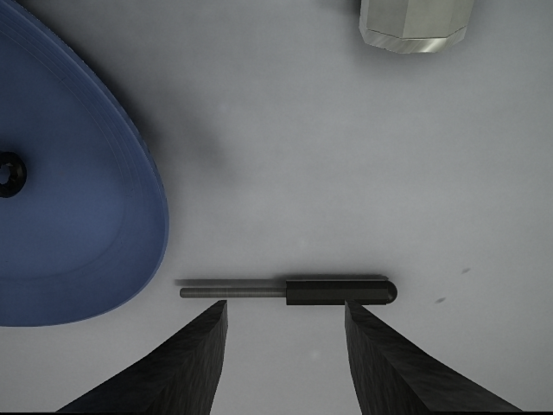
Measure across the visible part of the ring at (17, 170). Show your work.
Real span ~ 1.7 cm
Edges: (13, 152), (13, 196)
Apparent span = 196 - 152 = 44 px
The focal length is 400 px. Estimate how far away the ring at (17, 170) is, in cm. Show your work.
Distance from the camera = focal length * real span / apparent span = 400 * 1.7 / 44 = 15.5 cm
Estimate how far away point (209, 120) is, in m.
0.157
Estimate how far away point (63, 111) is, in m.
0.150
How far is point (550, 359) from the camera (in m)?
0.286
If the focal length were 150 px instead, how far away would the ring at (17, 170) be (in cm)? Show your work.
Distance from the camera = focal length * real span / apparent span = 150 * 1.7 / 44 = 5.8 cm
